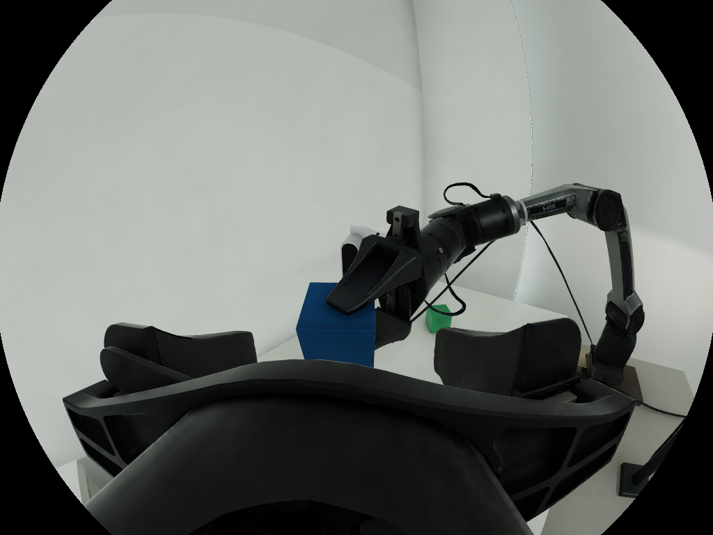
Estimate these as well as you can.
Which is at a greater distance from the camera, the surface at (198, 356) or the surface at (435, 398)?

The surface at (198, 356).

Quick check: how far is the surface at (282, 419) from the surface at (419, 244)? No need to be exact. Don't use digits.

Eight inches.

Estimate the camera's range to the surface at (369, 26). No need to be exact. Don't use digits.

Twenty inches.

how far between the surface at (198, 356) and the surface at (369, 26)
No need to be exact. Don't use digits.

Thirty-four inches.

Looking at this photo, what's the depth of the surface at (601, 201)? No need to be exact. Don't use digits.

Nine inches.

